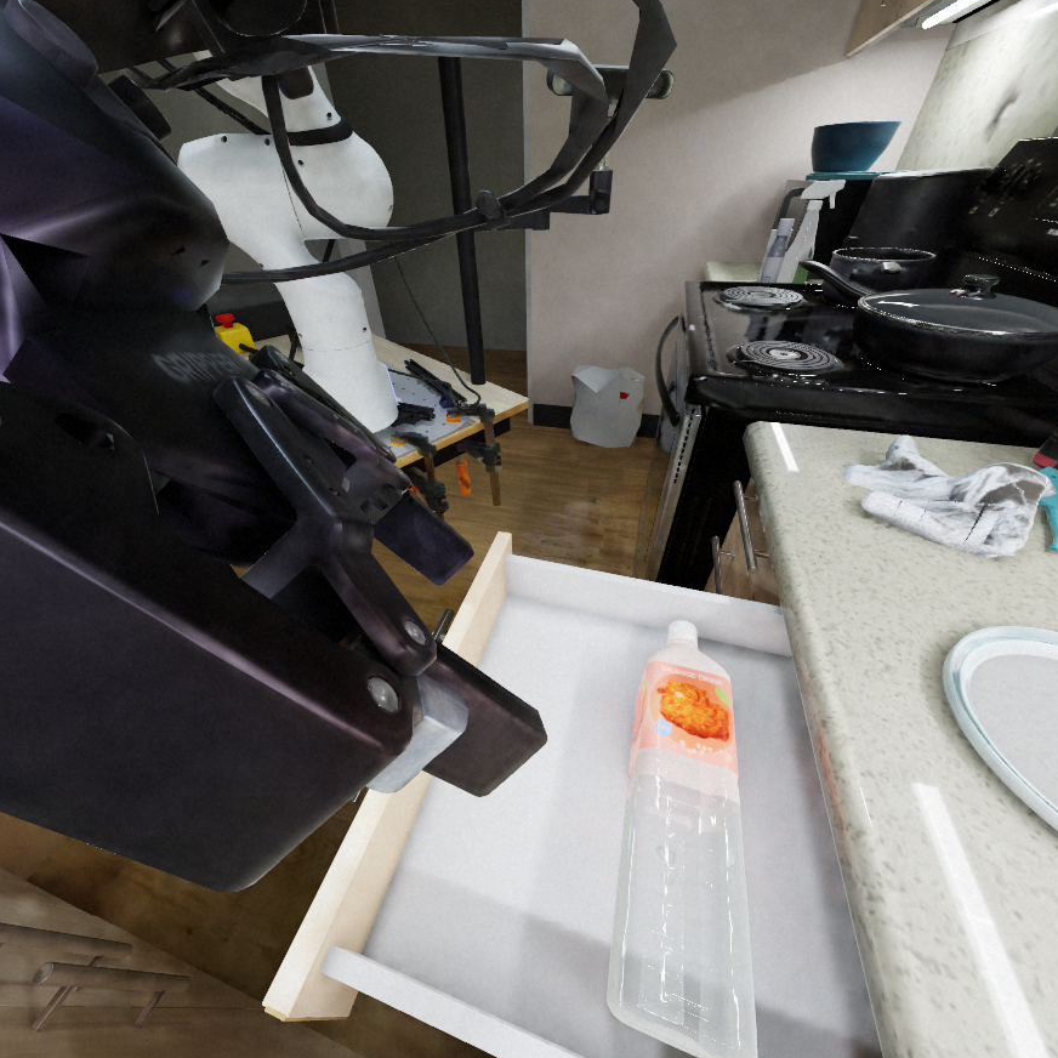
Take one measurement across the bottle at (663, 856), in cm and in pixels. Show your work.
Real span: about 8.8 cm
Opposite edges: (620, 860), (743, 851)
Span in pixels = sqrt((743 - 620)^2 + (860 - 851)^2) = 123 px
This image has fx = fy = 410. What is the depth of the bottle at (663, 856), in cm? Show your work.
Distance from the camera = focal length * real span / span in pixels = 410 * 8.8 / 123 = 29.3 cm
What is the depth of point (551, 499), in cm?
194.7
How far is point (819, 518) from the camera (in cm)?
47.4
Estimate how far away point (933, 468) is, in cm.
49.0
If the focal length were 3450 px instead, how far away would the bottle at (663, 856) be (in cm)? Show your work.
Distance from the camera = focal length * real span / span in pixels = 3450 * 8.8 / 123 = 246.8 cm
